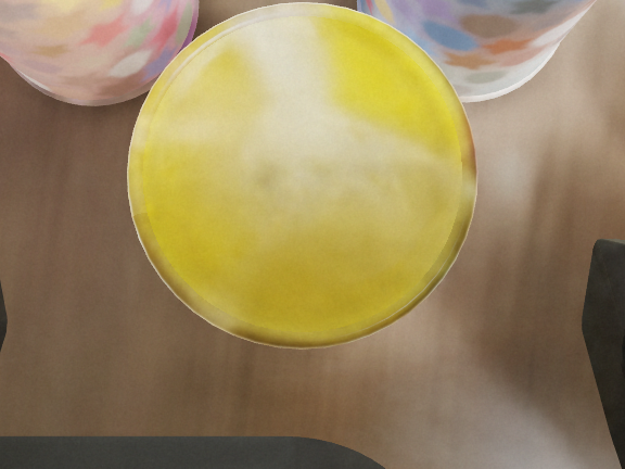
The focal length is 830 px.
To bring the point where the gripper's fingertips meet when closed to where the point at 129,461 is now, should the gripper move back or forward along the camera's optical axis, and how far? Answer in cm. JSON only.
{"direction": "back", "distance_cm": 8.3}

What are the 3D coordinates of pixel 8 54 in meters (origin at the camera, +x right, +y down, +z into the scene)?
(-0.075, -0.044, 0.204)

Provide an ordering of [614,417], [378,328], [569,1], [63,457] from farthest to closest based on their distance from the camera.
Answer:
1. [569,1]
2. [378,328]
3. [614,417]
4. [63,457]

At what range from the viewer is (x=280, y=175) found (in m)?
0.146

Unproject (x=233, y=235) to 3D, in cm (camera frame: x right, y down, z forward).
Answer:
(-1.4, 0.0, 14.6)

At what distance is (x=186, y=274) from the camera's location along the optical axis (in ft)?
0.476

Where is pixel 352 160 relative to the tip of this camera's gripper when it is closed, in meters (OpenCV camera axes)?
(0.010, -0.020, 0.031)

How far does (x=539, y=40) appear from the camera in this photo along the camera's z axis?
0.640ft

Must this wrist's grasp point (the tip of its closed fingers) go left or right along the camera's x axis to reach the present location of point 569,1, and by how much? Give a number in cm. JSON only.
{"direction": "right", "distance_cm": 5.6}

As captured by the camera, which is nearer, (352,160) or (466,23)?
(352,160)

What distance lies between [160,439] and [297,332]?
0.364 feet

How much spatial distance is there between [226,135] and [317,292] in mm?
32

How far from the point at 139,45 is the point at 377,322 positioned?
0.111 metres

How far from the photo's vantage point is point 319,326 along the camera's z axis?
0.144 m

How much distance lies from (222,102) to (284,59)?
0.014 m

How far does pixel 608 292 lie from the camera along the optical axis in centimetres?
10.7

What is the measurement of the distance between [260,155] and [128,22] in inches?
2.90

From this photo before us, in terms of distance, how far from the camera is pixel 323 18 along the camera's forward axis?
0.490 ft

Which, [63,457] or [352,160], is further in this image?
[352,160]

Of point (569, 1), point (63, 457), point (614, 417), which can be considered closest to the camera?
point (63, 457)

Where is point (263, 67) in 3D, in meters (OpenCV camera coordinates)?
(-0.009, -0.030, 0.149)

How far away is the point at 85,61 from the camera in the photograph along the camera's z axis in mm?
207

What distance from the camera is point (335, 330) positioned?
0.144m

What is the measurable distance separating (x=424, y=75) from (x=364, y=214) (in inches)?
1.08

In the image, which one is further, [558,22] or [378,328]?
[558,22]

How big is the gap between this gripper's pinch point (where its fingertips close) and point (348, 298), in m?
0.031

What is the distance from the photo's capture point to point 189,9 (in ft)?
0.773
